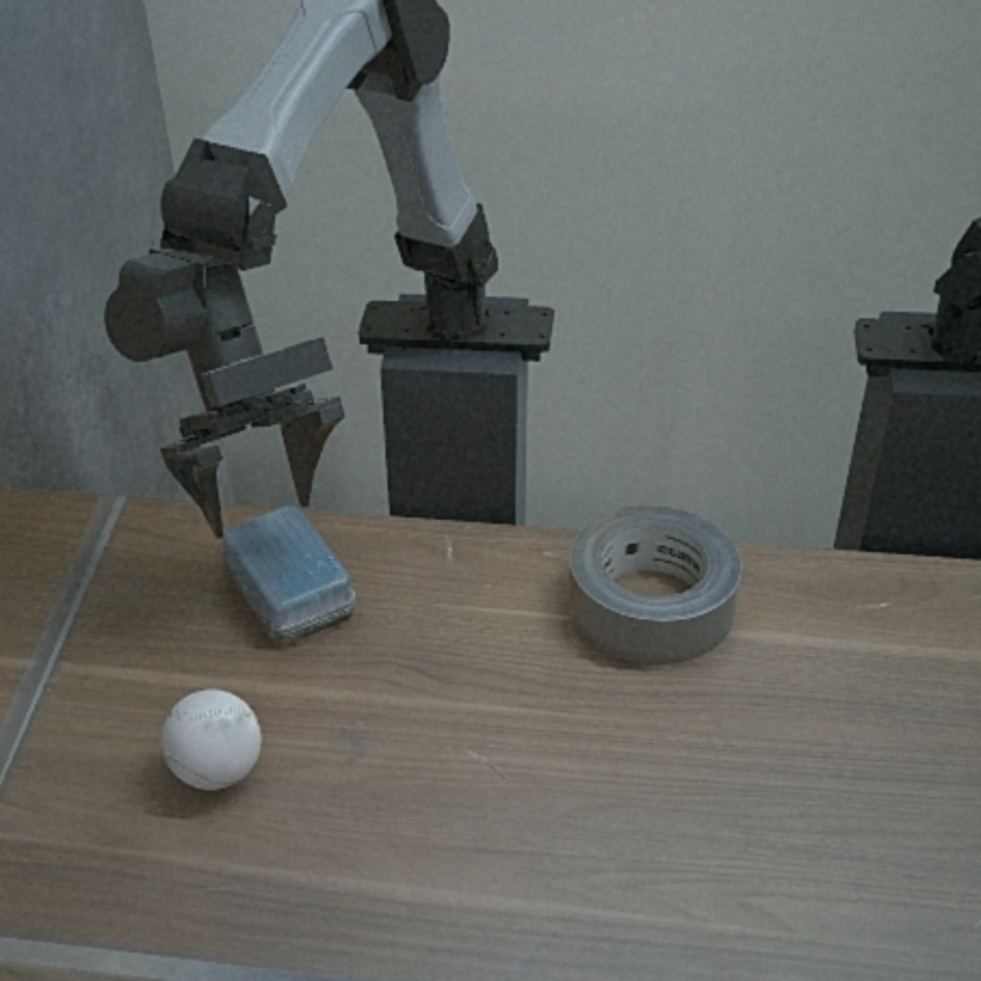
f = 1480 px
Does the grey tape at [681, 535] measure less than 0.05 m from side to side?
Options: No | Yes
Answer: No
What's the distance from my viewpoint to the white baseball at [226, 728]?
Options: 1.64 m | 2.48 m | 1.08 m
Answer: 1.08 m
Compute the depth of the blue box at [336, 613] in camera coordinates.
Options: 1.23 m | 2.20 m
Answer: 1.23 m
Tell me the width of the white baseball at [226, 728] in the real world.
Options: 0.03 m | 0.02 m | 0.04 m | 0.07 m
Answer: 0.07 m
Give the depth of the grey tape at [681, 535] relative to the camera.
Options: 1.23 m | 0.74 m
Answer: 1.23 m
